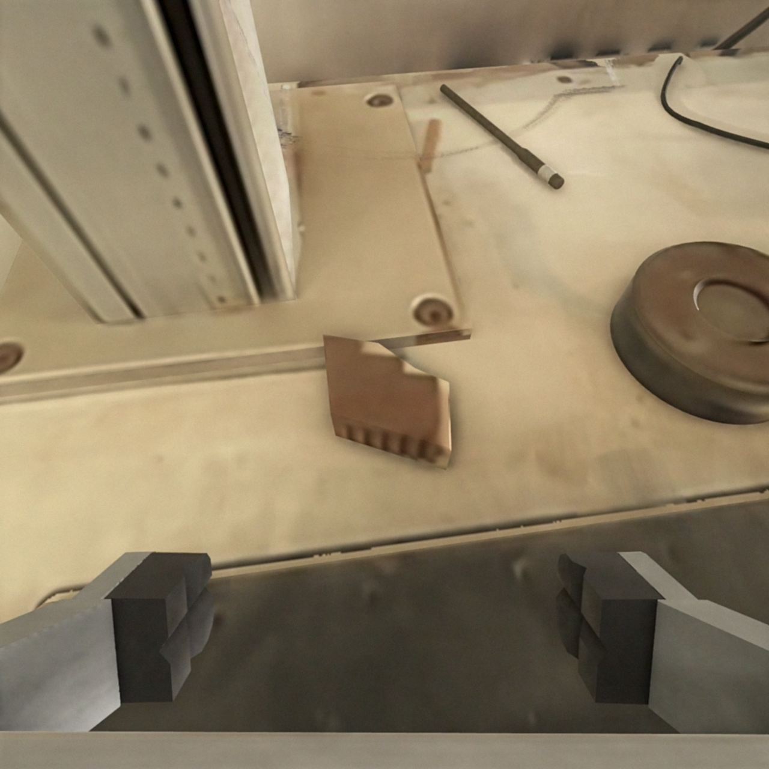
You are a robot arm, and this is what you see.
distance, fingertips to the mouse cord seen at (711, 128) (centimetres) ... 29.4
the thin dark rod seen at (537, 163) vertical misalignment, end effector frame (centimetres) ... up by 13.0
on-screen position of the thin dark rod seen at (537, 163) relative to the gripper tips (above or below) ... above
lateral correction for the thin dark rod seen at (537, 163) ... right
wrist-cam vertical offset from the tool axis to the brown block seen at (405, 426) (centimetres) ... up by 2.0
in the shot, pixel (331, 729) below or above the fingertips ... below
